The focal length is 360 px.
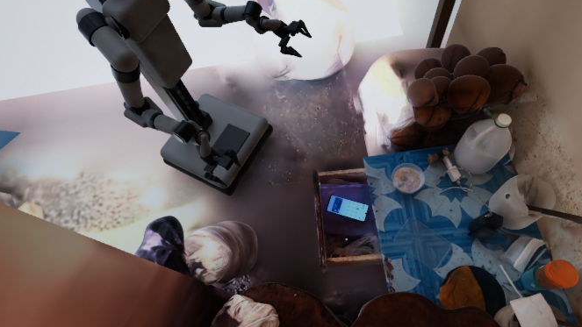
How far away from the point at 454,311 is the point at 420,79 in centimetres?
69.3

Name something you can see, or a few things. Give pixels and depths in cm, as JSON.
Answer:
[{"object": "white jug", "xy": [484, 143], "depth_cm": 119.2}, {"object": "sack", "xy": [220, 265], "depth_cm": 129.0}, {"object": "smartphone", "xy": [340, 204], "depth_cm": 142.2}, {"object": "white flat sheet", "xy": [530, 316], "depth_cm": 95.2}, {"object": "translucent plastic container", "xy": [520, 246], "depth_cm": 116.9}]

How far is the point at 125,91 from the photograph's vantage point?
4.119ft

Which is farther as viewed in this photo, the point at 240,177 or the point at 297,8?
the point at 297,8

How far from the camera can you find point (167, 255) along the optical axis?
4.043 feet

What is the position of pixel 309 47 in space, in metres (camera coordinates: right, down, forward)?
(0.112, -0.702, 2.185)

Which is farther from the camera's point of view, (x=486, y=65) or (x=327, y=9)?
(x=327, y=9)

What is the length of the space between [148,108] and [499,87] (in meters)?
1.222

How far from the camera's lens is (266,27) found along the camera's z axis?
137.8 centimetres

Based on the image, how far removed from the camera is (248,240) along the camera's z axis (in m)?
1.718

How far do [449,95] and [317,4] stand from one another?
144.3 centimetres

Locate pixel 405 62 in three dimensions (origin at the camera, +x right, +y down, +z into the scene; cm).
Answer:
(46.5, -40.8, 145.3)

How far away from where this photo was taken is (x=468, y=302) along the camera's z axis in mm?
1128

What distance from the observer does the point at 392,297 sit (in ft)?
3.460

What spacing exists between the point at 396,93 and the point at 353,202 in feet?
1.494

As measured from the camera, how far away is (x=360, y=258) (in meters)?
1.284

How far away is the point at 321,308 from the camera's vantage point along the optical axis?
47.10 inches
